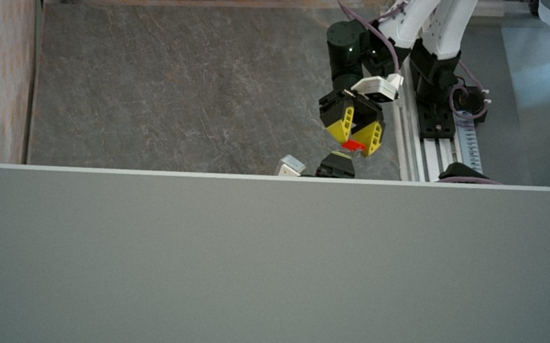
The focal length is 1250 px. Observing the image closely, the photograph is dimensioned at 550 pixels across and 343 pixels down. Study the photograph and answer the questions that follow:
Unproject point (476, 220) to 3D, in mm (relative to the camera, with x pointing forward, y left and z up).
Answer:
(1207, -194, -47)

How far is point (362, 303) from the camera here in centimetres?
133.2

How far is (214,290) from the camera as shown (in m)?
1.309

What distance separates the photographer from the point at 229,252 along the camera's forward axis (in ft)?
4.104

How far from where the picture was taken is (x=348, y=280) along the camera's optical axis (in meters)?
1.294

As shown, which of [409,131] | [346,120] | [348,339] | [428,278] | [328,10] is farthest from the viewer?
[328,10]

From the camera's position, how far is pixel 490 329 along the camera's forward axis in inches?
54.26

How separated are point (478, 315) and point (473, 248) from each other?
0.136 metres

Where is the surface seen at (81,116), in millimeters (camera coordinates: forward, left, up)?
(2408, 372, 106)

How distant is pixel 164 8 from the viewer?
2610 millimetres

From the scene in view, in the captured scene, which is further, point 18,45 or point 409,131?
point 409,131

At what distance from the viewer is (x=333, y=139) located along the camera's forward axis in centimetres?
241.4

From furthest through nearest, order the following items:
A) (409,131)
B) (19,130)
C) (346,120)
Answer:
1. (409,131)
2. (19,130)
3. (346,120)

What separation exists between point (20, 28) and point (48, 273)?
112.0 centimetres

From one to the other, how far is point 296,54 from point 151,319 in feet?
4.176

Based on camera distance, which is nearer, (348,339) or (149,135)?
(348,339)

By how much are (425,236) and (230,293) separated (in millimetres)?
221

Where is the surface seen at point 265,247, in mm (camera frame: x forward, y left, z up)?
(1245, 9, -76)

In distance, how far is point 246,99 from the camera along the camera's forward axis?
2.464 metres

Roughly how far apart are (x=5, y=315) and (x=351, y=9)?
4.826 feet

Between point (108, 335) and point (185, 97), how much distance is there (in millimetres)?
1126

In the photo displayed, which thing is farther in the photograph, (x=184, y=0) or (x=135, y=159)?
(x=184, y=0)

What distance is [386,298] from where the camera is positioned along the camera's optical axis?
4.341 feet
